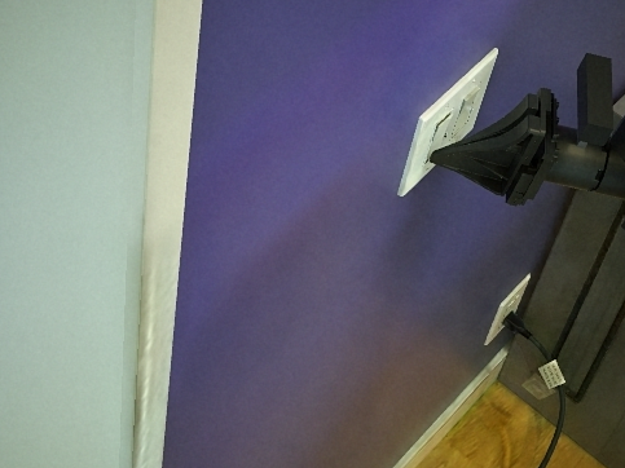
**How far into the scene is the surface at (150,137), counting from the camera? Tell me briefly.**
1.01 m from the camera.

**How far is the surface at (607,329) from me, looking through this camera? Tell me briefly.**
The depth is 2.45 m.

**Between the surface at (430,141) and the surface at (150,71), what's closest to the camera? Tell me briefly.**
The surface at (150,71), I think.

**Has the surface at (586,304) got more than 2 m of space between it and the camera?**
Yes.

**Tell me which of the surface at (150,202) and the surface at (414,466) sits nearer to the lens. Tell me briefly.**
Looks like the surface at (150,202).

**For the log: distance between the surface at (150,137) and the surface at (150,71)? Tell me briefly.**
About 0.07 m apart.

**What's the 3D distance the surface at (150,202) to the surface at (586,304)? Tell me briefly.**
Estimated: 1.48 m.

